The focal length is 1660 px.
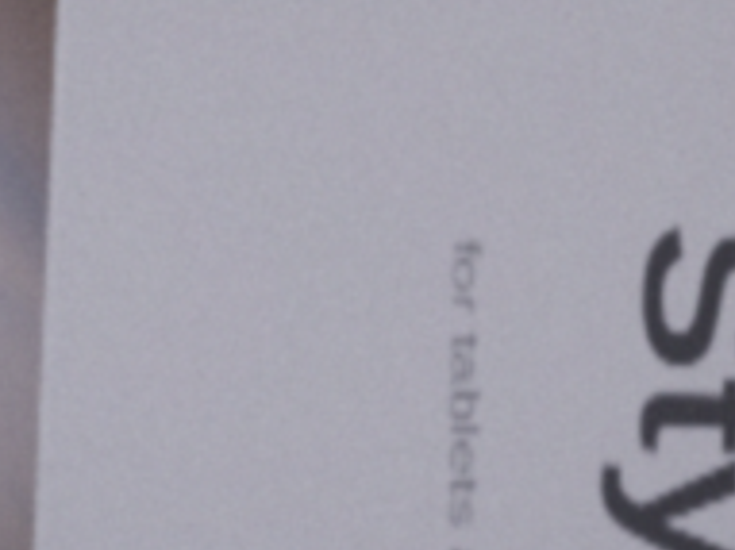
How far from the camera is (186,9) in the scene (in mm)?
97

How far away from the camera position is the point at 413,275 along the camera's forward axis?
0.094 meters

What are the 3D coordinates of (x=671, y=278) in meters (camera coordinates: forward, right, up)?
(0.092, 0.017, 0.000)

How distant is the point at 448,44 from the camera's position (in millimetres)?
95

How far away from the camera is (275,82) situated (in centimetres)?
9.6

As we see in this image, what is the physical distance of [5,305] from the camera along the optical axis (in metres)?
0.150

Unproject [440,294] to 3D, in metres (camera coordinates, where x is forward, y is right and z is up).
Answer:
(0.093, 0.004, -0.001)

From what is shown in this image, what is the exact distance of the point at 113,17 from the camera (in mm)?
97

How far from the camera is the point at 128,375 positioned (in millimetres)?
94

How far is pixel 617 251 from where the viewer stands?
93 millimetres

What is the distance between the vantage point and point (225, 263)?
0.095 metres
